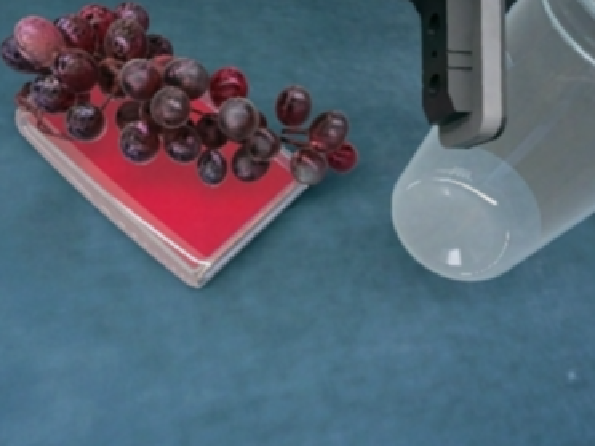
> What's the straight distance from the spot at pixel (288, 298) over to the dark red grapes seen at (135, 74)?
A. 12 cm
B. 32 cm
C. 19 cm
A. 12 cm
> What's the camera's distance to the spot at pixel (187, 107)?
A. 18 cm
B. 12 cm
A. 18 cm
> What distance separates the spot at pixel (187, 107) from the spot at pixel (130, 288)?
A. 8 cm
B. 12 cm
C. 17 cm
D. 6 cm
A. 8 cm
> how far apart the spot at pixel (471, 143) and the spot at pixel (389, 338)
A. 12 cm
B. 7 cm
C. 4 cm
A. 12 cm
> Depth-wise, the spot at pixel (389, 338) or the dark red grapes seen at (135, 74): which comes first?
A. the spot at pixel (389, 338)
B. the dark red grapes seen at (135, 74)
B. the dark red grapes seen at (135, 74)
> Camera distance of the spot at pixel (471, 143)?
A. 24 cm
B. 12 cm
B. 12 cm
